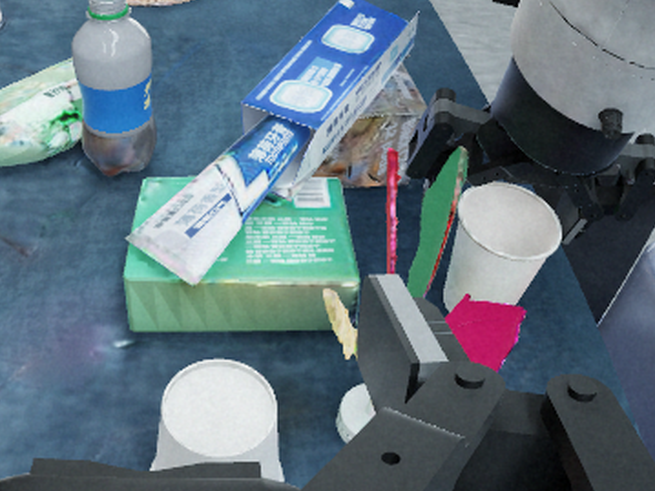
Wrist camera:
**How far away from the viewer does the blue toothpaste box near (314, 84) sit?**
0.497 metres

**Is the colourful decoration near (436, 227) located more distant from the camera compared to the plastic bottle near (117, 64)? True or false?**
False

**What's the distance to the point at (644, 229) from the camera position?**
0.696 metres

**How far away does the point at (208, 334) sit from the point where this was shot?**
0.461 metres

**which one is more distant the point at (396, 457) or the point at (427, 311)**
The point at (427, 311)

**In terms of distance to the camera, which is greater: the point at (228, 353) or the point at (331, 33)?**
The point at (331, 33)

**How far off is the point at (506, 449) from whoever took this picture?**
0.109 metres

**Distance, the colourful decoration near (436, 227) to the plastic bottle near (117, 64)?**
0.263 metres

